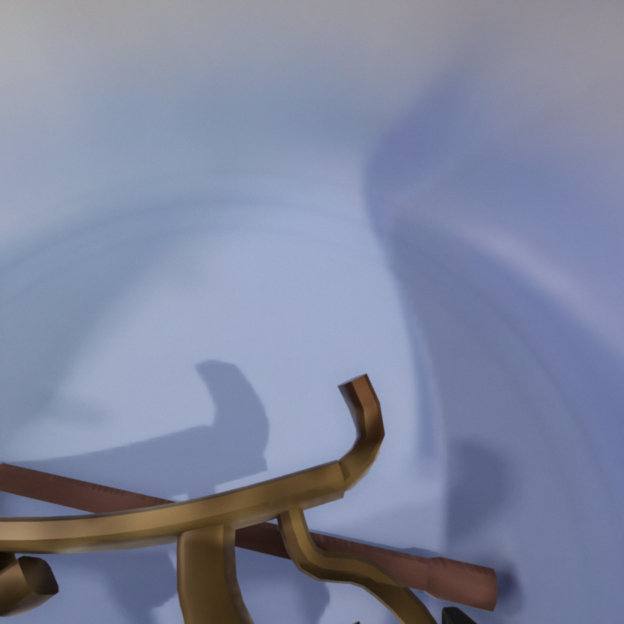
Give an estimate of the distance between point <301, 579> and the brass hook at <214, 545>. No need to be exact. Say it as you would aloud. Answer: four centimetres
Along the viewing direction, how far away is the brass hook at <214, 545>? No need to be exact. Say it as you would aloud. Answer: nine centimetres
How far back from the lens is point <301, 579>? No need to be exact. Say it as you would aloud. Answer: twelve centimetres
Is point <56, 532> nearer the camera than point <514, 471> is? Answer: yes
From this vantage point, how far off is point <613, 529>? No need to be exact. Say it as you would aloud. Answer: twelve centimetres
